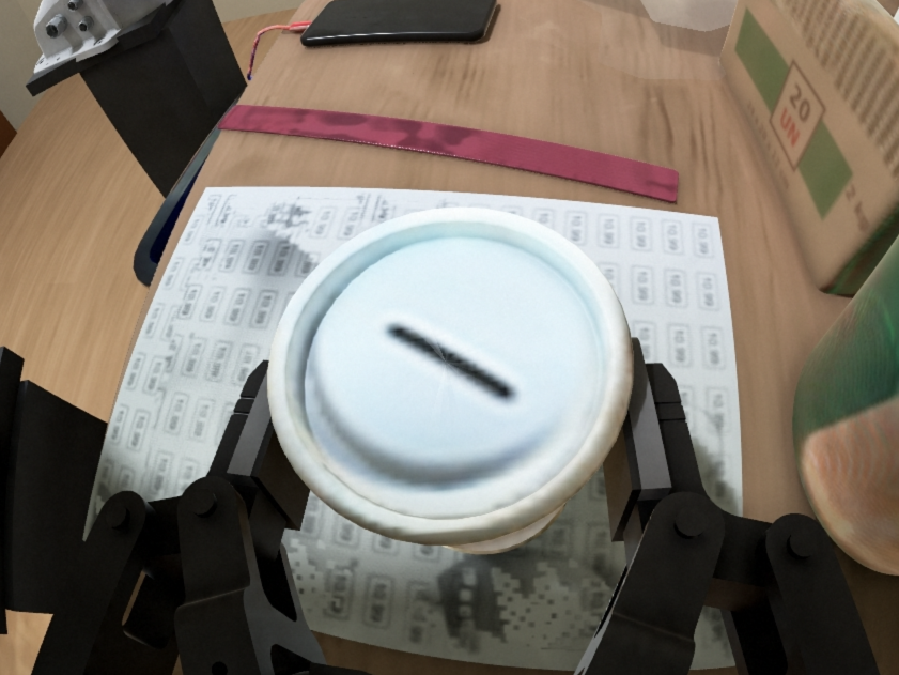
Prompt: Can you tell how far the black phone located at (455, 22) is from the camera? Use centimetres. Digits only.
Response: 32.6

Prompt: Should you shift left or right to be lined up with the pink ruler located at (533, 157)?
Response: right

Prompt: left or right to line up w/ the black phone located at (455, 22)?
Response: left

